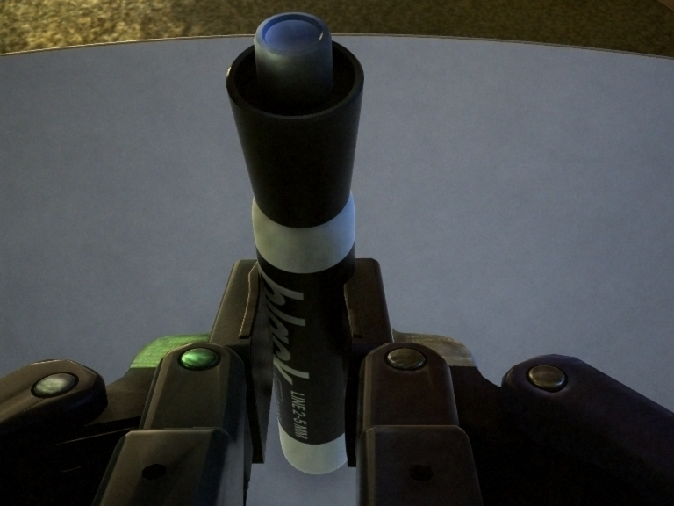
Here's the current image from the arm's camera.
A straight line from the surface at (x=197, y=479) to the surface at (x=517, y=429) would be 4.3 cm long.
From where the picture was taken, the surface at (x=299, y=397) is about 16.1 cm away.
Taking depth into account, the surface at (x=560, y=209) and the surface at (x=427, y=305) are 6.3 cm apart.
Of the two, the surface at (x=70, y=365) and the surface at (x=427, y=305), the one nearest the camera is the surface at (x=70, y=365).
The nearer to the camera, of the surface at (x=517, y=429) and the surface at (x=560, y=209), is the surface at (x=517, y=429).
